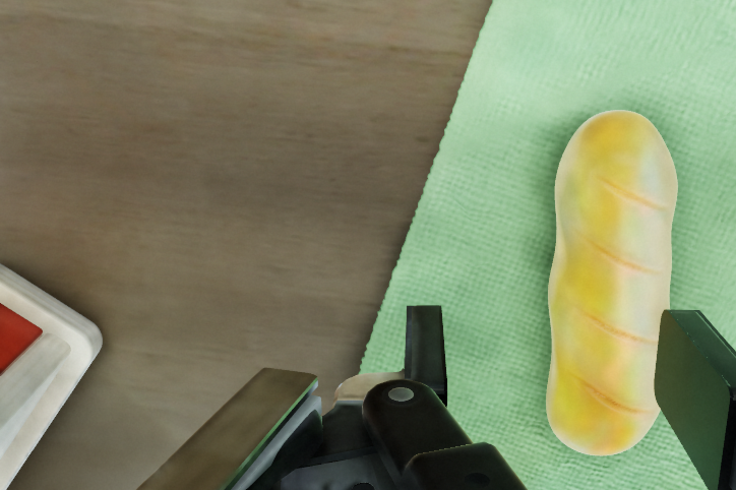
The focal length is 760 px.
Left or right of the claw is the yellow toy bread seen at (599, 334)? right
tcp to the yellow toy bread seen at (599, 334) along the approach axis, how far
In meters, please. 0.030 m
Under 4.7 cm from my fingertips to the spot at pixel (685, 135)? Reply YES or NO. NO
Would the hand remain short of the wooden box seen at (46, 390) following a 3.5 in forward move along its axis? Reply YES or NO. NO
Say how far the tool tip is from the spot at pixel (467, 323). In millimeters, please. 63 mm
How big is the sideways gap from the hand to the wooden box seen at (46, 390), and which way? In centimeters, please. 14.2 cm left
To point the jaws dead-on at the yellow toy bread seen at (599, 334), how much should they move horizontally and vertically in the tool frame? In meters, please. 0.020 m right / 0.012 m down
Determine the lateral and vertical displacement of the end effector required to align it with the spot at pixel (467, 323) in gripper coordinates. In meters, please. 0.013 m left / 0.022 m down
